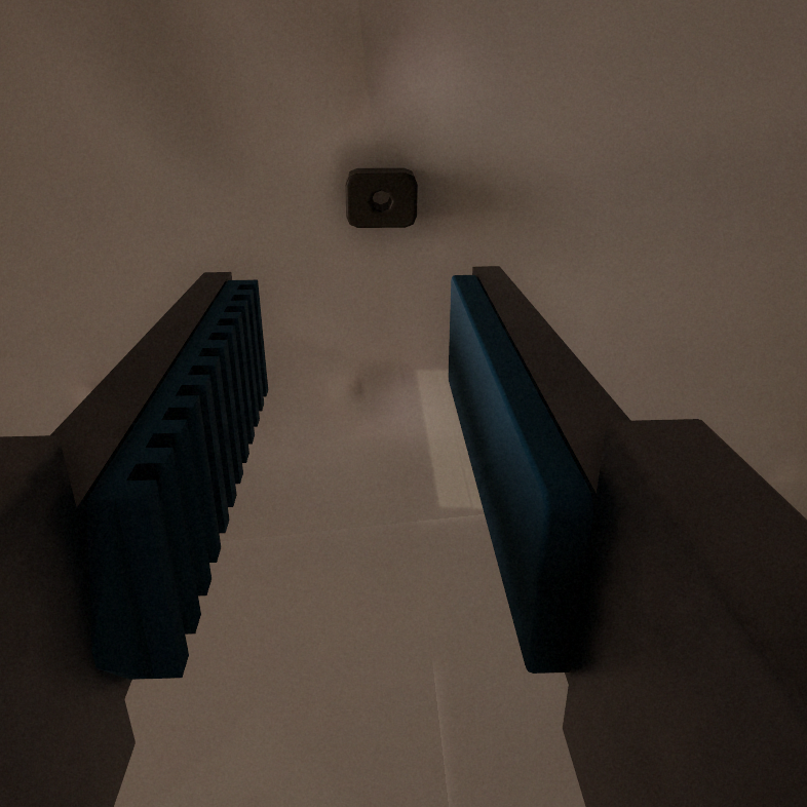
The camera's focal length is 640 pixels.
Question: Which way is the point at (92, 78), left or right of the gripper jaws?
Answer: left

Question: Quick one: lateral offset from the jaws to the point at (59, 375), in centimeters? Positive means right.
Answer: -6.2

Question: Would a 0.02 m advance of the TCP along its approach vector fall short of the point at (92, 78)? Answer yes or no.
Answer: yes

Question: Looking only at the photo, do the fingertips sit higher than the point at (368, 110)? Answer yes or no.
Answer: no

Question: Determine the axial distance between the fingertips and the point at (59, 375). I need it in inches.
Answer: 1.5

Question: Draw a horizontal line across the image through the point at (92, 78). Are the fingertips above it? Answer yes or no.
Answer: no

